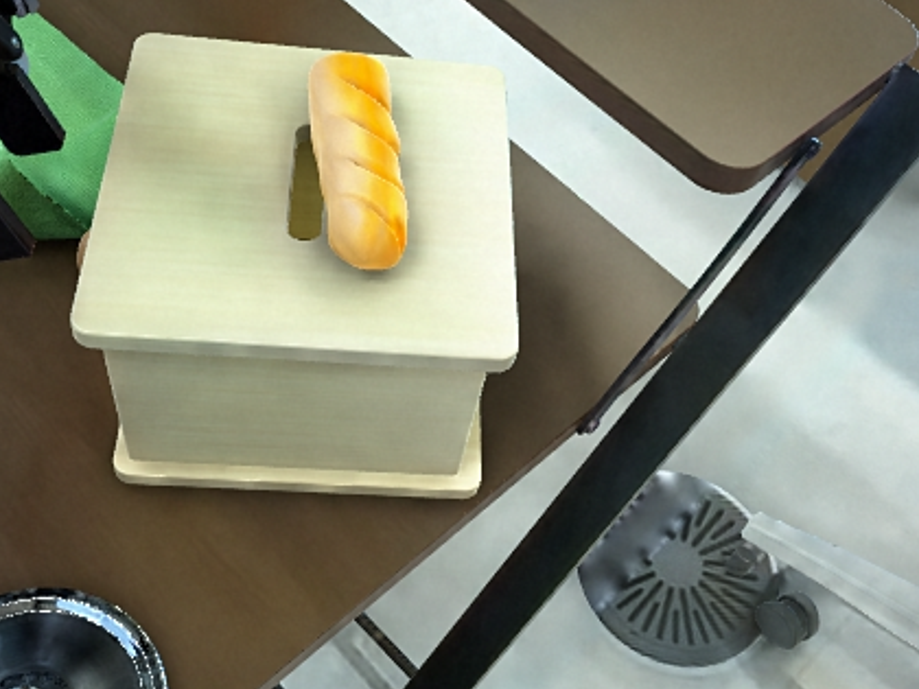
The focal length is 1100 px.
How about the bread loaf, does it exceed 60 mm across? No.
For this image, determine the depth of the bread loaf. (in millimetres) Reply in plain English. The bread loaf appears at a camera distance of 378 mm.
